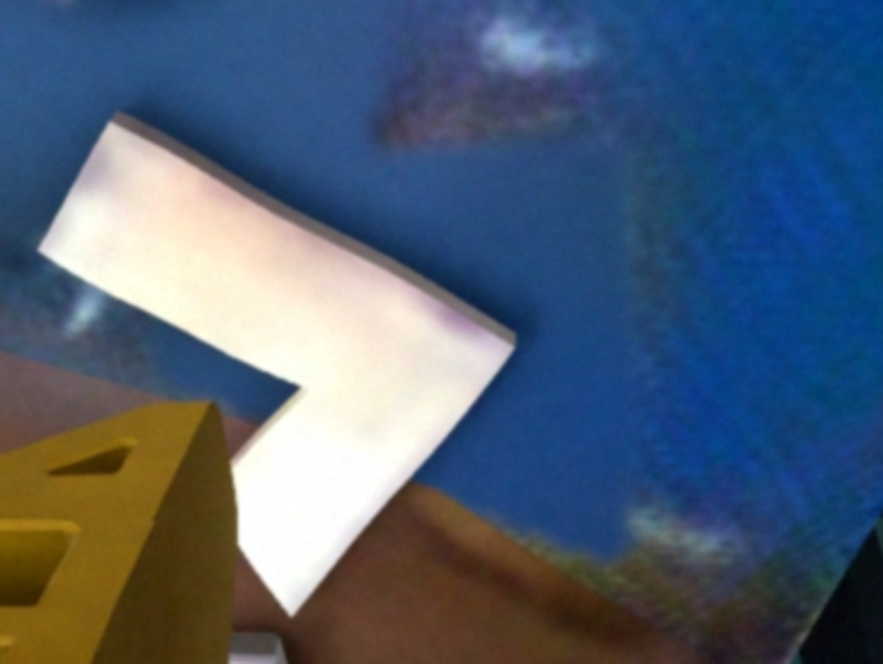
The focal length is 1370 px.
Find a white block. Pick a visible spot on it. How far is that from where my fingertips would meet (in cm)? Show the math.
Where the fingertips would meet: pixel (601, 439), depth ~ 10.4 cm
White block: pixel (352, 322), depth ~ 23.0 cm
Forward = object depth - fingertip depth = 23.0 - 10.4 = 12.6 cm
Right of the fingertips ~ -3.2 cm
Down from the fingertips ~ -1.2 cm
Total distance = sqrt(forward**2 + right**2 + down**2) = sqrt(12.6**2 + (-3.2)**2 + (-1.2)**2) = 13.1 cm
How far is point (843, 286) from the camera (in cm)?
23.0
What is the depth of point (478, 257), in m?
0.230
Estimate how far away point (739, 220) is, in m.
0.225
